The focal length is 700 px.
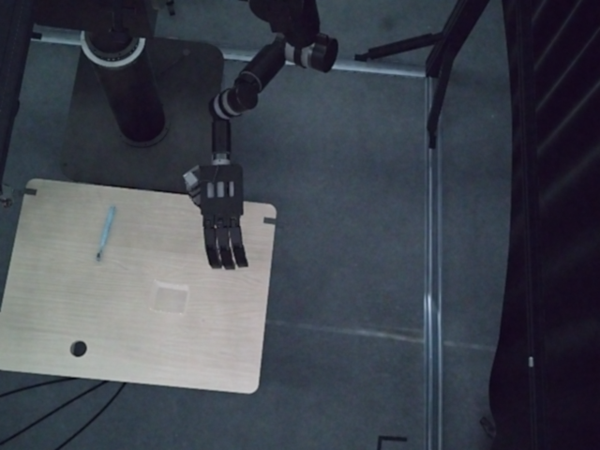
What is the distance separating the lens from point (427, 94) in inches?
120.80

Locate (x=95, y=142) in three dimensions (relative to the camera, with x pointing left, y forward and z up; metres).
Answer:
(0.733, 2.494, 0.297)

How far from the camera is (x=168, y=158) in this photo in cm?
250.0

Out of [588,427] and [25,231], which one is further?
[25,231]

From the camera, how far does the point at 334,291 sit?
2834mm

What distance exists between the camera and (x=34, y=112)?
9.605 feet

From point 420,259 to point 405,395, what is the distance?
0.556 m

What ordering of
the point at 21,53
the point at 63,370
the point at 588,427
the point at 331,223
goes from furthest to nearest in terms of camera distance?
1. the point at 331,223
2. the point at 63,370
3. the point at 588,427
4. the point at 21,53

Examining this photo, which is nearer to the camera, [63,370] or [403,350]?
[63,370]

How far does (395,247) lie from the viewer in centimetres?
290.1

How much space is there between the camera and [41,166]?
287.1 centimetres

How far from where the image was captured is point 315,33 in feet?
6.028

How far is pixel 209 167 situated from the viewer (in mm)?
1811

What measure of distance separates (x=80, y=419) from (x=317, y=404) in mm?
903

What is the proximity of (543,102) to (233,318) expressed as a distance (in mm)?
1458

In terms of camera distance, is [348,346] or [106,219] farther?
[348,346]

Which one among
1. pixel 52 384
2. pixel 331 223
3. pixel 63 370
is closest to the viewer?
pixel 63 370

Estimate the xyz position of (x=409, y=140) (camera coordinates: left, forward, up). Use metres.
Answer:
(-0.475, 3.028, 0.369)

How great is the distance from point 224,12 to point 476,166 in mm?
1308

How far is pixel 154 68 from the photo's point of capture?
2584 mm

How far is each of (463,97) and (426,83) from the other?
0.180 metres

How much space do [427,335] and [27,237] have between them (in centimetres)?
155.0

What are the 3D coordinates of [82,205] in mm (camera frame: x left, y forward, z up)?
(691, 2208, 61)
